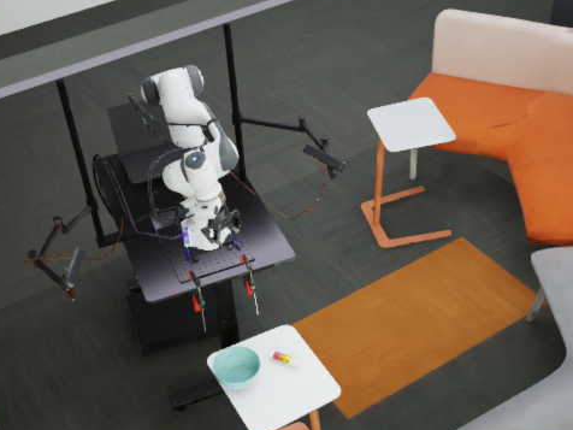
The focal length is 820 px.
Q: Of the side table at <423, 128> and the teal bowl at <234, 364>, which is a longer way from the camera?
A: the side table
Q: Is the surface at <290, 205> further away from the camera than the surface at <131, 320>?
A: yes
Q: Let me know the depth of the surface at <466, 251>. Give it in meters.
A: about 4.30 m
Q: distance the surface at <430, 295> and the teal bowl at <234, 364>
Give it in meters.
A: about 1.44 m
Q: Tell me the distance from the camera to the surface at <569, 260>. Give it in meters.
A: about 3.56 m
